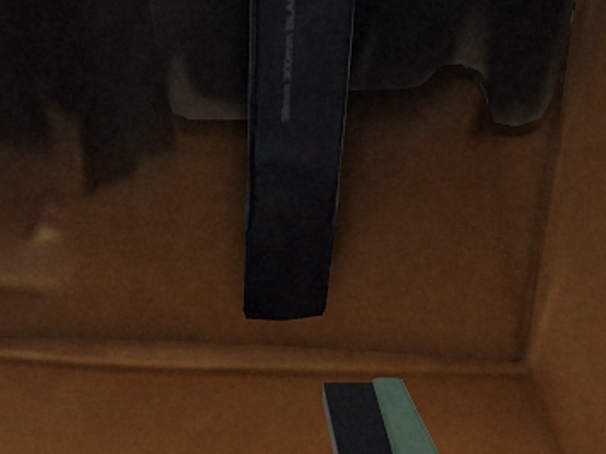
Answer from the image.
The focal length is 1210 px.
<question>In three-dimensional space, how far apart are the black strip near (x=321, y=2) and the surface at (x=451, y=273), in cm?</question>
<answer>14.7</answer>
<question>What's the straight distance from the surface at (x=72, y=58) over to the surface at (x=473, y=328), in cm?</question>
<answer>21.8</answer>
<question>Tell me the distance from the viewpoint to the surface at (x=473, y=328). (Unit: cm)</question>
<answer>56.2</answer>
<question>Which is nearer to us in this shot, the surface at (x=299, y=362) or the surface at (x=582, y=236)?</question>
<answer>surface at (x=582, y=236)</answer>
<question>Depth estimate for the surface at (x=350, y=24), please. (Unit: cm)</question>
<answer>47.2</answer>
